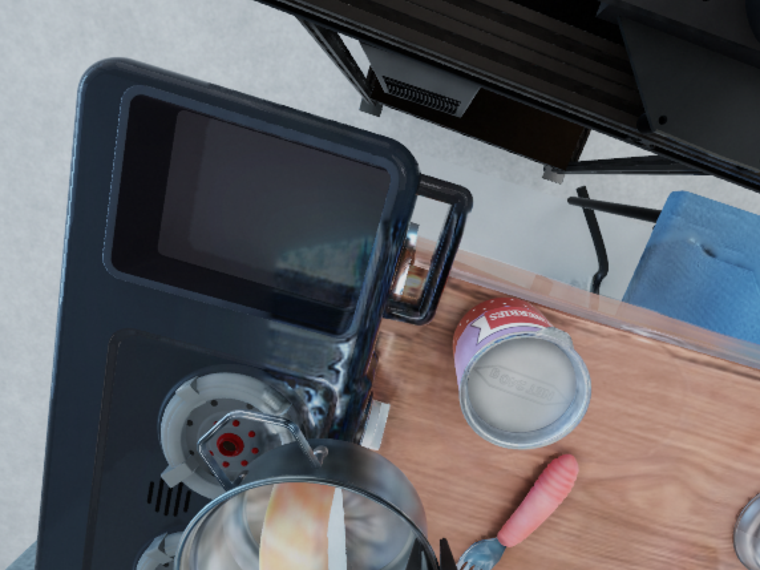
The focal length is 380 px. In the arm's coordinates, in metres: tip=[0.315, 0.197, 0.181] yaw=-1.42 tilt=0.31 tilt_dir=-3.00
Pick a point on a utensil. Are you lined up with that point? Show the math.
Utensil: pixel (536, 501)
Going straight down, the gripper lands at: (429, 401)
Error right in the picture: about 0.073 m
Error up in the picture: about -0.068 m
Picture right, in the arm's axes = (cos(yaw), sin(yaw)) = (cos(-1.42), sin(-1.42)) = (0.150, -0.989)
Picture up, in the arm's axes = (-sin(yaw), cos(yaw)) = (0.989, 0.150)
Move = error right * picture right + error up * picture up = 0.073 * (0.150, -0.989) + (-0.068) * (0.989, 0.150) = (-0.056, -0.082) m
Goal = tip + move = (0.315, 0.197) + (-0.056, -0.082) = (0.259, 0.115) m
Distance to move = sqrt((-0.056)^2 + (-0.082)^2) = 0.099 m
Lined up (within 0.02 m)? 0.099 >= 0.02, so no
